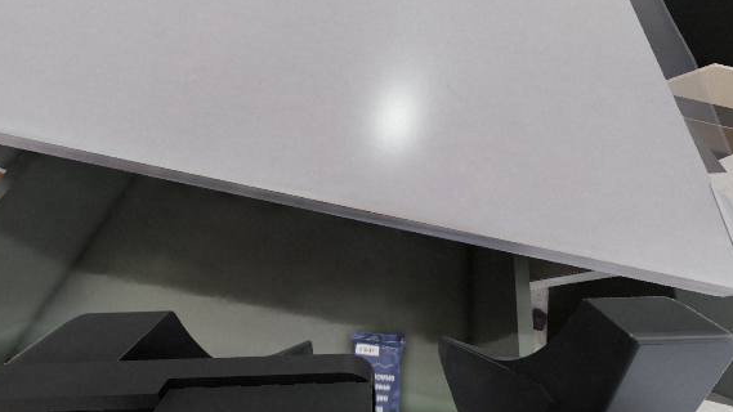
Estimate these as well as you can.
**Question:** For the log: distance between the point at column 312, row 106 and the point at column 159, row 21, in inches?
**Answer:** 4.9 inches

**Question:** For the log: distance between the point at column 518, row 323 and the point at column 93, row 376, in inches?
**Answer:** 11.3 inches

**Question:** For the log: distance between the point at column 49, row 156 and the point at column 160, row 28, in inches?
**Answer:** 9.4 inches

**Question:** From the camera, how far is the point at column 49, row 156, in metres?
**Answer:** 0.278 metres

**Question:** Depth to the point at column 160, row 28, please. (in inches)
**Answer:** 6.6 inches

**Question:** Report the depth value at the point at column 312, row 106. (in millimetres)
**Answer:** 151 millimetres

